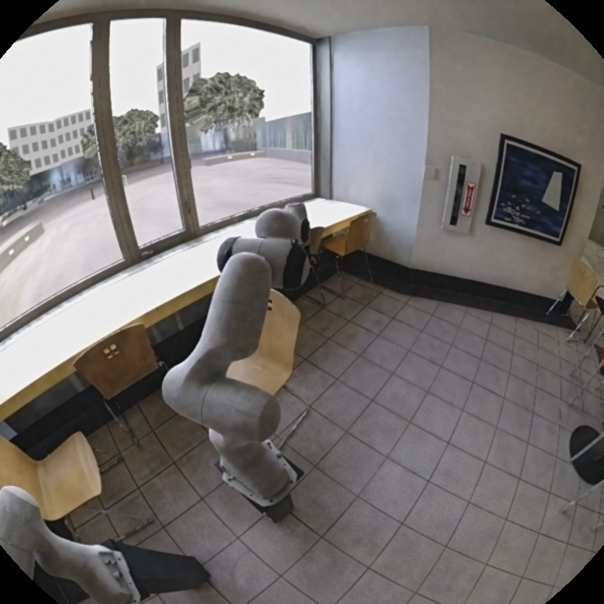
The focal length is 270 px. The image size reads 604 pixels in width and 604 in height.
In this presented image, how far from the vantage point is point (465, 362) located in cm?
186.8

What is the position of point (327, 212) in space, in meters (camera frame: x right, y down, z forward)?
(0.260, -0.910, 2.611)

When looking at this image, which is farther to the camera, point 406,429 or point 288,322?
point 406,429

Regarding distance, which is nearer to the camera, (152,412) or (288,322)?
(288,322)

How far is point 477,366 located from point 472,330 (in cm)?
47.5

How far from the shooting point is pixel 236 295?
1.510ft

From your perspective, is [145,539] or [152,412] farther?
[152,412]

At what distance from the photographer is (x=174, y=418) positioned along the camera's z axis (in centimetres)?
154.1

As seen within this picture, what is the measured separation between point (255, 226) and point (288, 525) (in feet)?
4.53

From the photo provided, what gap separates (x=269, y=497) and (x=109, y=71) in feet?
7.90

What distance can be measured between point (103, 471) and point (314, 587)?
4.644 feet

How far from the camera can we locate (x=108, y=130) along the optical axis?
119.8 cm

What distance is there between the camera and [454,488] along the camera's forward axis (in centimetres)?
108.8

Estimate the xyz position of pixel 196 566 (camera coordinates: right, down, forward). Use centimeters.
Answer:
(-49.4, 123.6, 73.3)

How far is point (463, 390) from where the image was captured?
165.5cm

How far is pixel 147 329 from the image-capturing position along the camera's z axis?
1.76 m

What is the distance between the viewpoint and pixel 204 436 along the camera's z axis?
4.762 ft
